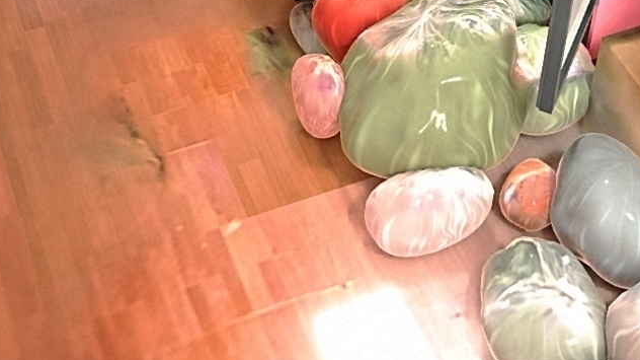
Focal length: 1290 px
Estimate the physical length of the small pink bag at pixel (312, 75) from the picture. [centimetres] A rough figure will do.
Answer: 25 centimetres.
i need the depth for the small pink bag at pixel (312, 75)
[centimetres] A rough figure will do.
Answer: 360 centimetres.
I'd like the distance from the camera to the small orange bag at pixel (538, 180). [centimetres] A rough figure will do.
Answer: 350 centimetres.
